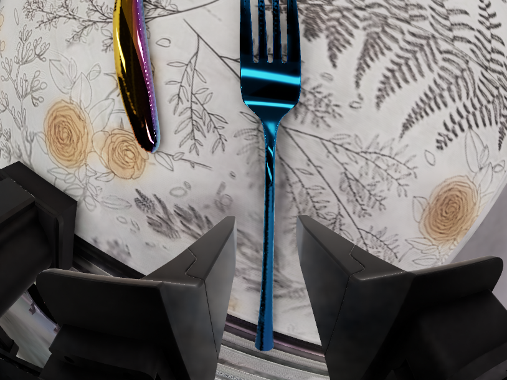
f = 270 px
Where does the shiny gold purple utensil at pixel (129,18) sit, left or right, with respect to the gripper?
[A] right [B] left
B
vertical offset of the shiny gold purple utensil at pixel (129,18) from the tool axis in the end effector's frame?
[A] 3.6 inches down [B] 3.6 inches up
B
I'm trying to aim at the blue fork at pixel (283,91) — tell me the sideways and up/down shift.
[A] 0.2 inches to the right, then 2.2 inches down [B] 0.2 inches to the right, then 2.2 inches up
B
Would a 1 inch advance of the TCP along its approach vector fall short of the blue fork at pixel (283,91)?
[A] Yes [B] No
B
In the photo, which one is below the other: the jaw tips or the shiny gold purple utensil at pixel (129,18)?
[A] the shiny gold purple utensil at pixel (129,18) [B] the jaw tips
B
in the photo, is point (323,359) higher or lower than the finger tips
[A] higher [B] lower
B
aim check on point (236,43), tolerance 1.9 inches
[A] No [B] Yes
A
